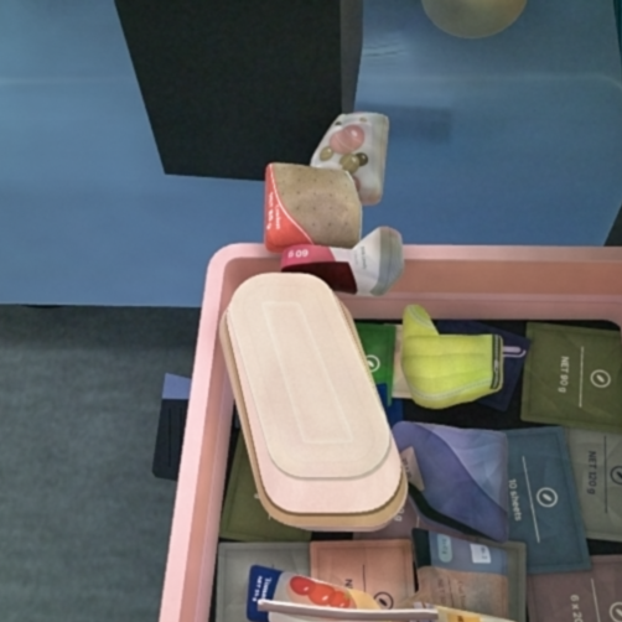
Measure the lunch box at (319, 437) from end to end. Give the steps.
Actual span ≈ 15.1 cm
Opposite edges: (279, 272), (343, 531)
Span in pixels = √((343 - 279)² + (531 - 272)²) = 267 px
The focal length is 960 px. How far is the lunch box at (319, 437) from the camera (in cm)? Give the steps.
Distance = focal length × actual span / span in pixels = 960 × 15.1 / 267 = 54.3 cm
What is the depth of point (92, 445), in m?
1.05
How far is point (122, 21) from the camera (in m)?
0.60
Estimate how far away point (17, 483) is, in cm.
104.5
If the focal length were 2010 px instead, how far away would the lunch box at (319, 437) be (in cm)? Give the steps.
Distance = focal length × actual span / span in pixels = 2010 × 15.1 / 267 = 113.7 cm
